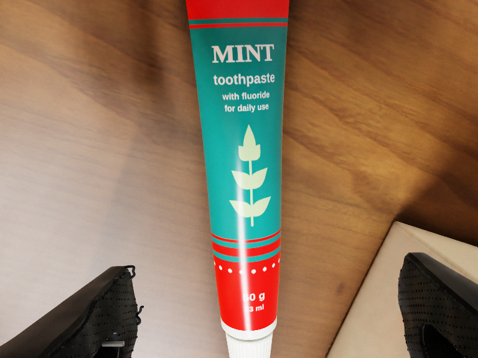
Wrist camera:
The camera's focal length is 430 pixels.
| the spot at (431, 213) left/right from fingers | Right: 7.3 centimeters. |
| finger alignment to the spot at (307, 46) | Right: 1.7 centimeters and up: 3.4 centimeters. |
| estimated depth of the spot at (208, 226) | 16.0 centimeters. |
| forward reach from the fingertips to the spot at (431, 213) | 7.5 centimeters. |
| end effector approach distance the spot at (307, 46) | 7.9 centimeters. |
| gripper lateral delta to the spot at (208, 226) | Left: 1.8 centimeters. |
